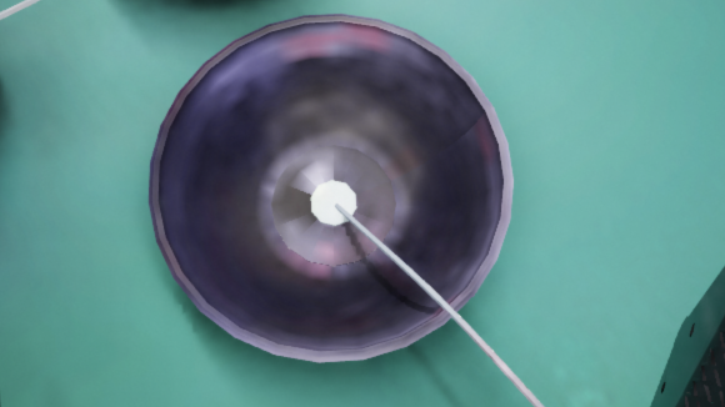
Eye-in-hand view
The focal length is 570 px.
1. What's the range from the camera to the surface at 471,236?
Maybe 13.2 cm.
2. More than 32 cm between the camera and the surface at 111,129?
nope
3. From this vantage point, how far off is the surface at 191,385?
The camera is 14.2 cm from the surface at 191,385.
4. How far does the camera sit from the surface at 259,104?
Estimated at 14.6 cm.
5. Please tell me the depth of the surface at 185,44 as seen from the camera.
I'd estimate 16.5 cm.
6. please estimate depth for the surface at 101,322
The camera is 14.5 cm from the surface at 101,322.
